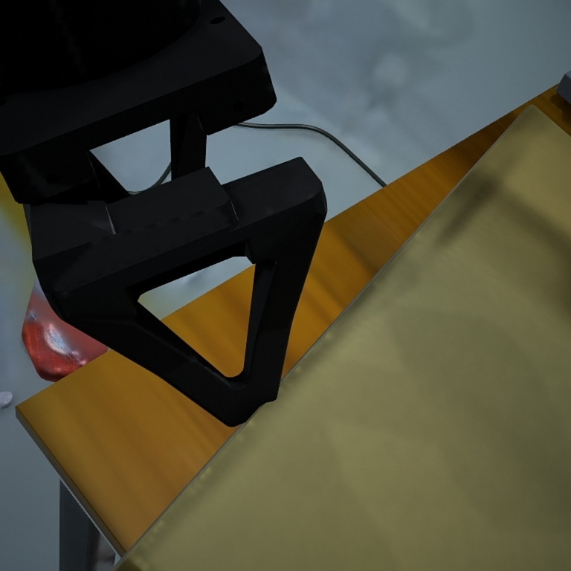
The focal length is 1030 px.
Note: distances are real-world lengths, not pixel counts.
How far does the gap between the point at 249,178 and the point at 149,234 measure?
3.3 centimetres

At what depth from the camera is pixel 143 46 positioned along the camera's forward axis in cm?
24.4

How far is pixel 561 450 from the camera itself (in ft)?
1.042

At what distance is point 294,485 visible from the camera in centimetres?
27.4

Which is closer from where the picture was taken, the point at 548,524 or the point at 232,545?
the point at 232,545

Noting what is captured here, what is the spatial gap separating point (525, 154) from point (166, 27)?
0.599 feet

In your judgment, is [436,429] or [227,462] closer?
[227,462]

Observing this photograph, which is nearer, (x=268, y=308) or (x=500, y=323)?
(x=268, y=308)

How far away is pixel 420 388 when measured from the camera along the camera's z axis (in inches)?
12.12

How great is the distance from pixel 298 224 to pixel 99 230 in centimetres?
4.5

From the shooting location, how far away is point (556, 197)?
0.380 metres

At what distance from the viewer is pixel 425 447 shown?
297mm

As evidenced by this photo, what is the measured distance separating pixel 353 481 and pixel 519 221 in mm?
130

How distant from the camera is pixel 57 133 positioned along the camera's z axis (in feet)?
0.738

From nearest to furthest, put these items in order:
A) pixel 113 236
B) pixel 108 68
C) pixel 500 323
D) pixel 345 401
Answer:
pixel 113 236, pixel 108 68, pixel 345 401, pixel 500 323

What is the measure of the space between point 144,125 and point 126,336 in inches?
1.98

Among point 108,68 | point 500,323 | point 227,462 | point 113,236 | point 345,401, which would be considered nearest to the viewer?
point 113,236

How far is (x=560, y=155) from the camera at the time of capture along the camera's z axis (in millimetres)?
394

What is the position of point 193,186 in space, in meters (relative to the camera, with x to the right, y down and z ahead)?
(-0.021, -0.023, 0.237)

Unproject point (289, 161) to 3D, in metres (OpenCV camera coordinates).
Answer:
(0.001, -0.030, 0.248)

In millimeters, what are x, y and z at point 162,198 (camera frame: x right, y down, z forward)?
(-28, -20, 236)

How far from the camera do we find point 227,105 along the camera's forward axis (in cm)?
23.2

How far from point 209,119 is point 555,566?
164 millimetres
